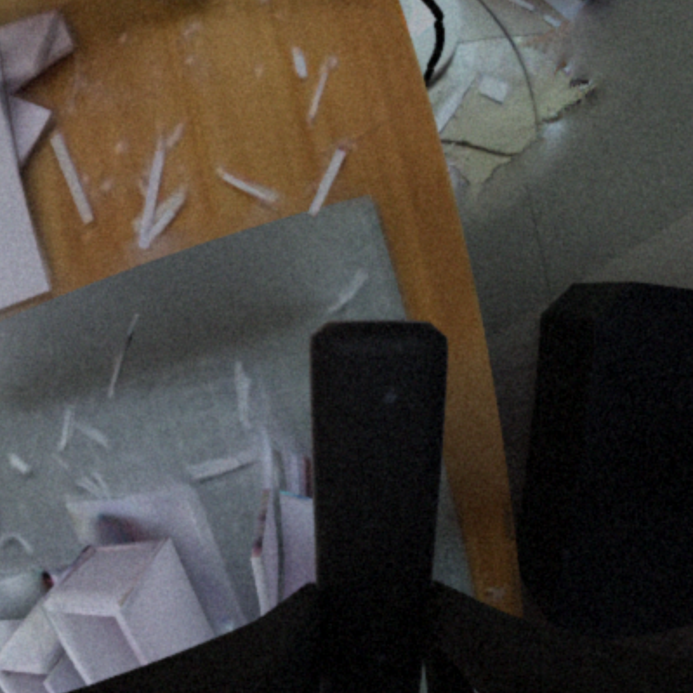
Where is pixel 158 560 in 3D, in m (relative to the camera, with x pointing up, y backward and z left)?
(-0.083, -0.182, 0.074)

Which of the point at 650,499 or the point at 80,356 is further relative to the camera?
the point at 650,499

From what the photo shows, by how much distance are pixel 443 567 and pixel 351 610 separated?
0.130 metres

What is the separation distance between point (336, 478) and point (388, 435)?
0.038 ft

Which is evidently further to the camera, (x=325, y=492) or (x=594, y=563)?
(x=594, y=563)

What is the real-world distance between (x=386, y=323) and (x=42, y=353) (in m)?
0.171

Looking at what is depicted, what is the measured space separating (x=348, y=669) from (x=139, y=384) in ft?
0.465

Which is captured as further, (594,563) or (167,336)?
(594,563)

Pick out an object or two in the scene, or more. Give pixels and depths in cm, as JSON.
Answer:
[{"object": "grey cutting mat", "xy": [183, 299], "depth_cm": 19.1}]

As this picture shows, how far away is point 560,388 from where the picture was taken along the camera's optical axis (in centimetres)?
77.8

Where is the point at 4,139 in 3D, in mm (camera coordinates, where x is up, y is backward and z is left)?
(91, -178, 146)

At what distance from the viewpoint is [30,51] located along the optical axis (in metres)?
0.177

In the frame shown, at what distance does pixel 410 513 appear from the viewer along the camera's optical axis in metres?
0.086

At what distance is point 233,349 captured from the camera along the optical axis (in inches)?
7.60

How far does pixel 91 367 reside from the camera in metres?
0.193

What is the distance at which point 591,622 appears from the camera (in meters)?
0.717

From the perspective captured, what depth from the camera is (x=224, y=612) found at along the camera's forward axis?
0.670 ft

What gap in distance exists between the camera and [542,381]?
2.800ft
